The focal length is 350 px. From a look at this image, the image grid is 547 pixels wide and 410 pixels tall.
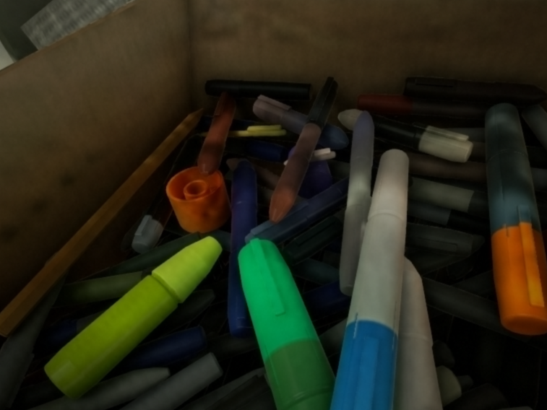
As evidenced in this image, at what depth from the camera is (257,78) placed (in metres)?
0.195

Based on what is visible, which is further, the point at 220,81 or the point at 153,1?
the point at 220,81

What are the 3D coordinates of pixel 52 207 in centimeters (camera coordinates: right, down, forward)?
(-8.8, 0.1, 14.1)

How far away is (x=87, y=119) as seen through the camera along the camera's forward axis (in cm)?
14.7

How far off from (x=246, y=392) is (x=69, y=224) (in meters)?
0.102

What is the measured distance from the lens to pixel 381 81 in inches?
6.96

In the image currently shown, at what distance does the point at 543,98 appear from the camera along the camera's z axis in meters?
0.151

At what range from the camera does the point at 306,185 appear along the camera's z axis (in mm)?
160

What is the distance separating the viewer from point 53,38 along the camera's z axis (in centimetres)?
110.8

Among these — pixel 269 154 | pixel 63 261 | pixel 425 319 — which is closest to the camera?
pixel 425 319

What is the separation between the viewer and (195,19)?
7.38 inches

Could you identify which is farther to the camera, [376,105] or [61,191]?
[376,105]

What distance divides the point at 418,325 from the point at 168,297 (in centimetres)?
7.6

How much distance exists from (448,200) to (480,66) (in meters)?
0.066

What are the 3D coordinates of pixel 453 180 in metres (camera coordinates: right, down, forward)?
(0.080, -0.011, 0.156)

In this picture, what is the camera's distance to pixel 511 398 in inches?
4.16

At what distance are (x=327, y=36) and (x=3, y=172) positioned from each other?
5.79 inches
